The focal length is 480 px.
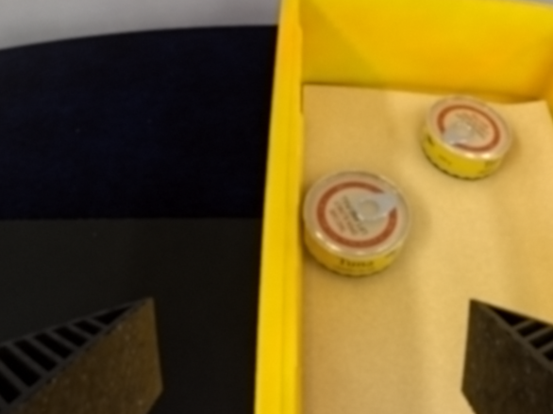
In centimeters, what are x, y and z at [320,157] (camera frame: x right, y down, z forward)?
(3.6, -4.1, 39.1)

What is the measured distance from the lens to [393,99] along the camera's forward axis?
427 mm

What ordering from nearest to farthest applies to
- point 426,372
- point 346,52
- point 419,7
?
1. point 426,372
2. point 419,7
3. point 346,52

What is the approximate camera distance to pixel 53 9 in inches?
21.50

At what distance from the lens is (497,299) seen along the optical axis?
0.310m

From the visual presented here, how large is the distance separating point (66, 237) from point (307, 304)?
0.655ft

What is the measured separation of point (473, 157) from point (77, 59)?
1.415ft

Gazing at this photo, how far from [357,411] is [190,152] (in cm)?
25.2

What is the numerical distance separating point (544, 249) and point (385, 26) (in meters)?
0.231

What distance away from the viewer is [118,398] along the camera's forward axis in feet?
0.312

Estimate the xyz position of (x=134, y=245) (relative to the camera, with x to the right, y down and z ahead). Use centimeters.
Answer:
(-10.9, 2.8, 35.3)

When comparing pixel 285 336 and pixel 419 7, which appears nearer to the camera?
pixel 285 336

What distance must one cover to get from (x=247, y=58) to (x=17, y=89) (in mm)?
265

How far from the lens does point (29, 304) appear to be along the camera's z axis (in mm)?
327

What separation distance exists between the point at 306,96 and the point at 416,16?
0.124 metres

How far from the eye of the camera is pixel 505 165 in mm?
381

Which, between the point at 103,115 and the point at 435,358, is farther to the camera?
the point at 103,115

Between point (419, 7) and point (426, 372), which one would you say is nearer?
point (426, 372)

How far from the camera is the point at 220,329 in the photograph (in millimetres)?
312

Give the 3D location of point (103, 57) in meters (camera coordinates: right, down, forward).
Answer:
(-0.196, -0.168, 0.500)

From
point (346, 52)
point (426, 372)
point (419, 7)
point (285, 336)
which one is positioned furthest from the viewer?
point (346, 52)

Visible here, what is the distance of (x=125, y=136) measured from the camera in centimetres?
42.4

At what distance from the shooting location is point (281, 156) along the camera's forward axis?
0.837 ft
